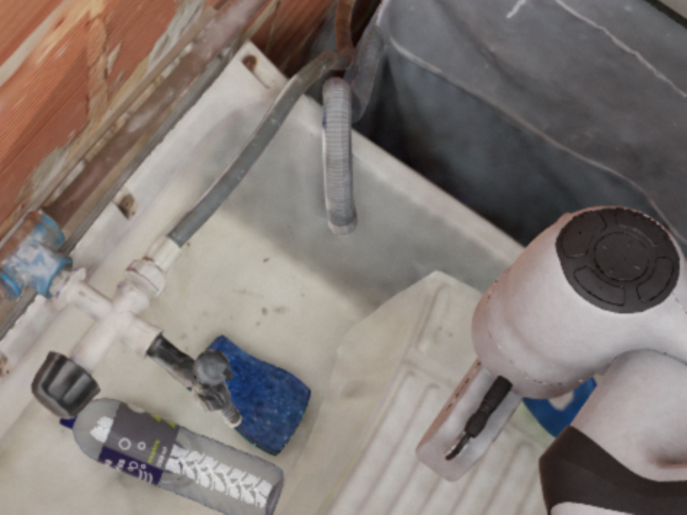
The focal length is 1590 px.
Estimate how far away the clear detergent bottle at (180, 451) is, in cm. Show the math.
Real size: about 5.7 cm
Edge pixels: (165, 488), (189, 430)
Apparent size = sqrt((189 - 165)^2 + (488 - 430)^2) = 63 px
Distance from the camera = focal length * real size / apparent size = 1590 * 5.7 / 63 = 143.9 cm
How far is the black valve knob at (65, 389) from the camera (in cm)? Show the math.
Real size: about 4.5 cm
Edge pixels: (40, 366), (85, 407)
Apparent size = sqrt((85 - 40)^2 + (407 - 366)^2) = 61 px
Distance from the camera = focal length * real size / apparent size = 1590 * 4.5 / 61 = 117.3 cm
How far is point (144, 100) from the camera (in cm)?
131.5
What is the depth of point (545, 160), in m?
1.674
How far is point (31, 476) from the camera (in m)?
1.499
